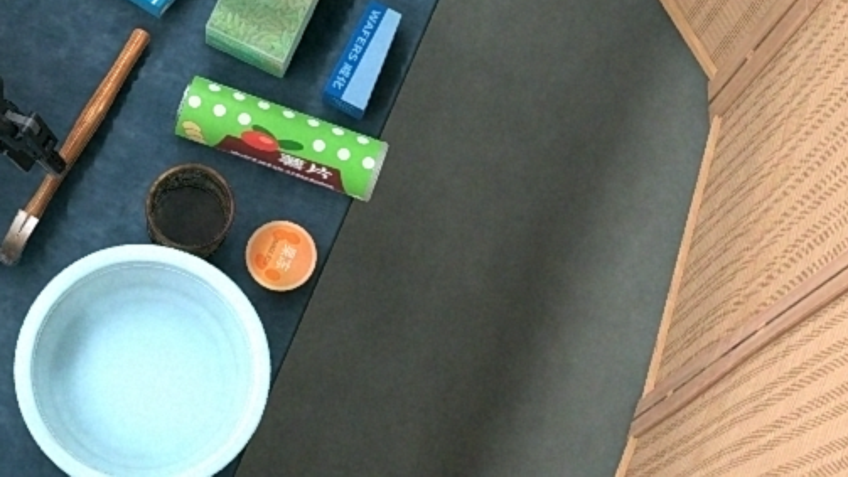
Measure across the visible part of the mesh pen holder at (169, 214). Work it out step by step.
True size ≈ 9.5 cm
Edge pixels: (147, 195), (232, 220)
Apparent size = sqrt((232 - 147)^2 + (220 - 195)^2) = 89 px
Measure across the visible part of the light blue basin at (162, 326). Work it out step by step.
True size ≈ 26.6 cm
Edge pixels: (15, 360), (269, 360)
Apparent size = 269 - 15 = 254 px
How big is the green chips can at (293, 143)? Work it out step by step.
True size ≈ 22.2 cm
Edge pixels: (180, 103), (372, 171)
Apparent size = sqrt((372 - 180)^2 + (171 - 103)^2) = 204 px
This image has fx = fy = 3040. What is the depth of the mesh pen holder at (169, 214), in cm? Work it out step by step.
Depth = focal length * true size / apparent size = 3040 * 9.5 / 89 = 324.5 cm
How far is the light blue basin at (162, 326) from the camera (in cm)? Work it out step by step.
Depth = focal length * true size / apparent size = 3040 * 26.6 / 254 = 318.4 cm
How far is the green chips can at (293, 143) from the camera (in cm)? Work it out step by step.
Depth = focal length * true size / apparent size = 3040 * 22.2 / 204 = 330.8 cm
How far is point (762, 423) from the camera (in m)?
3.015
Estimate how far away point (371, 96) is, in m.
3.408
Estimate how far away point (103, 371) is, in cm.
330.8
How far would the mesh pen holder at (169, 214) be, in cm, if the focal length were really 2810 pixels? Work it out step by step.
Depth = focal length * true size / apparent size = 2810 * 9.5 / 89 = 299.9 cm
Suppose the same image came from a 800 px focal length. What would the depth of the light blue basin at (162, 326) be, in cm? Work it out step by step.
Depth = focal length * true size / apparent size = 800 * 26.6 / 254 = 83.8 cm
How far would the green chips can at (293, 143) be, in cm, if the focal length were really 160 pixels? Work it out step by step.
Depth = focal length * true size / apparent size = 160 * 22.2 / 204 = 17.4 cm
